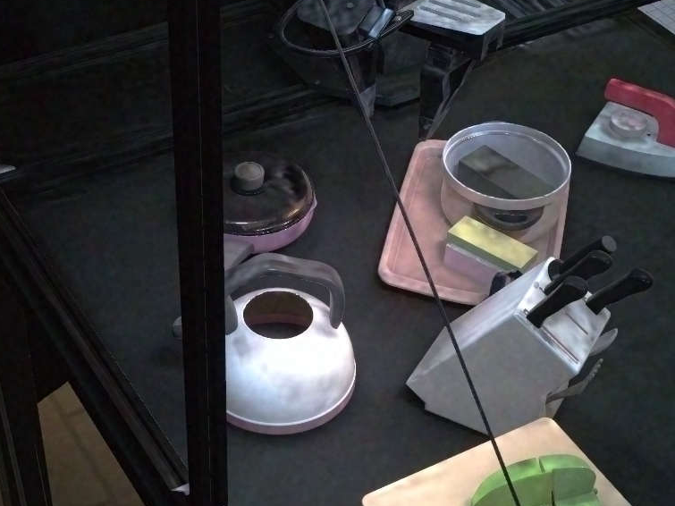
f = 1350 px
Say the depth of the surface at 265,93. Measure in cm. No need to be exact.
Answer:
About 136 centimeters
Who is nearer to the camera, the toy knife at 580,288 or the frying pan at 231,244?
Answer:
The toy knife
Please tell me the depth of the toy fork at 578,389 as seen from the camera. Measure in cm. No need to be exact.
Answer:
About 96 centimeters
Which of these is closer to the viewer: the white kettle at 283,328 or the surface at 603,46?
Answer:
The white kettle at 283,328
Find the real distance, not the image one, between the toy knife at 580,288 and the surface at 603,46. Measure in cm. No need to be exact.
Answer:
About 62 centimeters
How much is the distance from the surface at 564,172 to the toy fork at 578,389? Measure in cm. No need to be exact.
Answer:
About 29 centimeters
